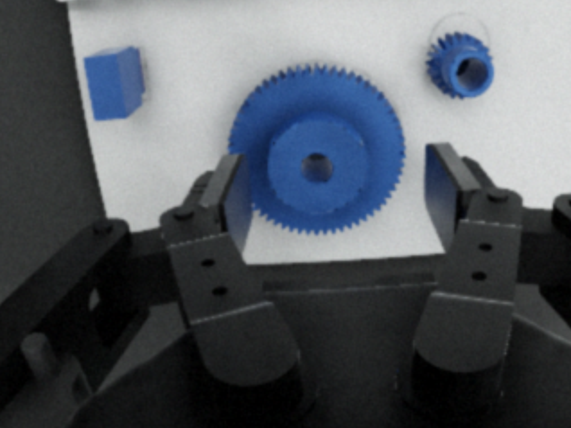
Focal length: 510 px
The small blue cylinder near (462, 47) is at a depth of 15.0 centimeters.
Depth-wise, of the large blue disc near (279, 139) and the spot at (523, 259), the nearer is the spot at (523, 259).
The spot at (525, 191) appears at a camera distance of 18.8 centimeters.
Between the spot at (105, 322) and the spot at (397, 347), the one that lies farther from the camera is the spot at (105, 322).
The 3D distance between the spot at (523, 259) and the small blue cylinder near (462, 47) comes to 7.7 centimeters.
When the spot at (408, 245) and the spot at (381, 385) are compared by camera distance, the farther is the spot at (408, 245).
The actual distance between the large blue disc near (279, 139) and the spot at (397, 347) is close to 10.1 centimeters.
